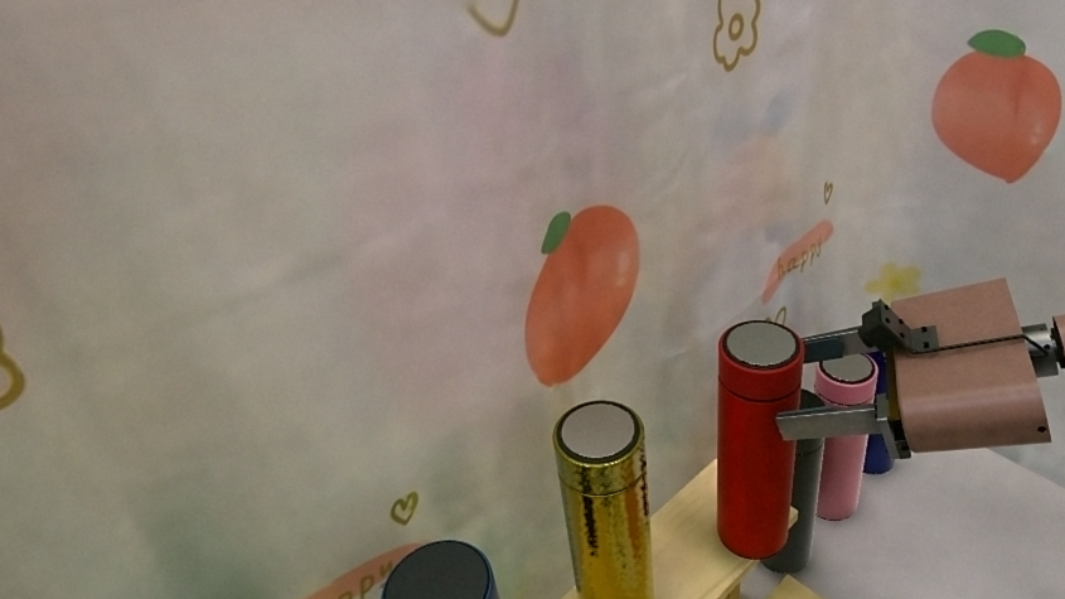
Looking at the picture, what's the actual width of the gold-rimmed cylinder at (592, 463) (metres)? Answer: approximately 0.062 m
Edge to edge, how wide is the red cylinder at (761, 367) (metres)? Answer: approximately 0.062 m
